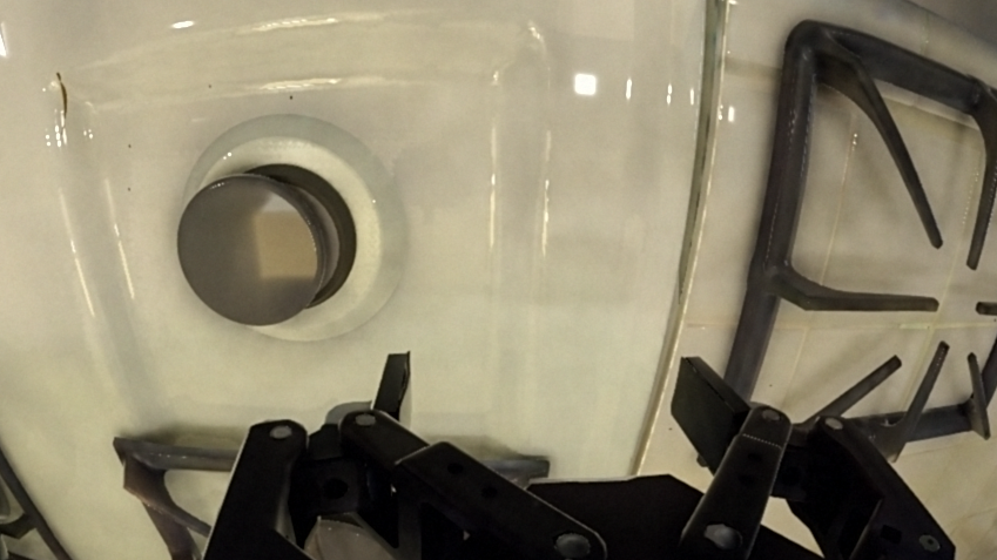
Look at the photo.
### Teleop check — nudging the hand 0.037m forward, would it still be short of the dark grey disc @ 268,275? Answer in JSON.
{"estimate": true}

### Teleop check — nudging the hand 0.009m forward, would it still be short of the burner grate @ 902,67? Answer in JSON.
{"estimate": true}

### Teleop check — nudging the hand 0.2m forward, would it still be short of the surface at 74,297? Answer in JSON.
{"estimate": false}

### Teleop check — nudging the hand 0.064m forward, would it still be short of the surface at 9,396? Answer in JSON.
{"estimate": true}

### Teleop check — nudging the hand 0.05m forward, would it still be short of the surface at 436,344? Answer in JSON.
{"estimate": true}

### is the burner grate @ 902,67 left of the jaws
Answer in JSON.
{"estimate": false}

